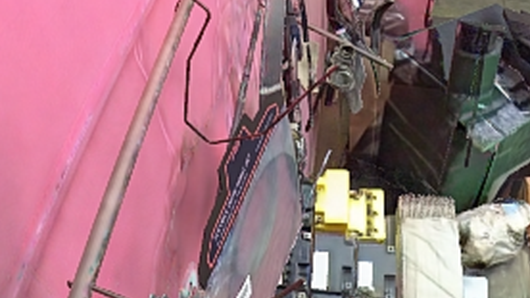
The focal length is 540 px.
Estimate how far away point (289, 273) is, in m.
0.863
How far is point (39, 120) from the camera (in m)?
0.246
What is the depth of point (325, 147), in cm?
219.9
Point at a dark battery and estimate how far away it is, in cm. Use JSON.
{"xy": [377, 268], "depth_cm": 85.7}
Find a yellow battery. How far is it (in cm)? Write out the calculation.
Location: (329, 216)
Edges: (331, 171), (331, 236)
Span in pixels = 236 - 171 = 65 px
Physical span ~ 11.8 cm
Depth = focal length * physical span / span in pixels = 540 * 11.8 / 65 = 98.0 cm
